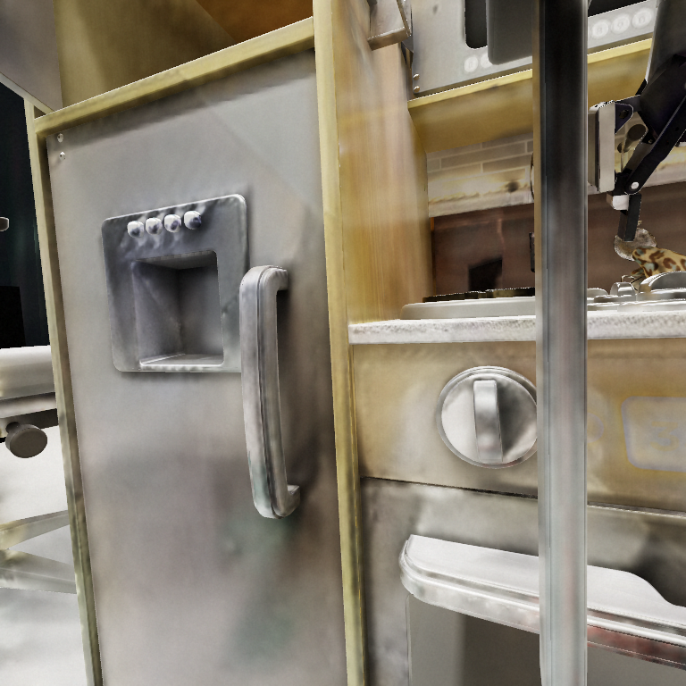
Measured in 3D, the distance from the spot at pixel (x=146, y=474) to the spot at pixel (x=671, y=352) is 0.361 meters.
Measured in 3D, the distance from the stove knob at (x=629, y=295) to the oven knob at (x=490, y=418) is 0.193 meters.
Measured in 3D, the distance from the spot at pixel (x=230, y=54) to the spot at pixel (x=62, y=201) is 0.192 meters.
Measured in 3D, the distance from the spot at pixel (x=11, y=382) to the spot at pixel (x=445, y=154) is 0.767 meters.
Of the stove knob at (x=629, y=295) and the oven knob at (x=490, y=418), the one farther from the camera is the stove knob.
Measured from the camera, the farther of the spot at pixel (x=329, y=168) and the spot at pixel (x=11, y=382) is the spot at pixel (x=11, y=382).
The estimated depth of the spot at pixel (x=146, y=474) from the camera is 0.314 meters.
